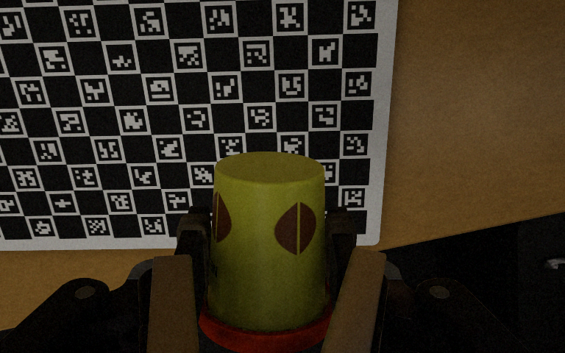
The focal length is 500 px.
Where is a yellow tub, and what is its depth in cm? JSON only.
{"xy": [248, 239], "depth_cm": 15.2}
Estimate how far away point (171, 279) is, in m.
0.12
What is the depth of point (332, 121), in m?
0.31
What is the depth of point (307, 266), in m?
0.16
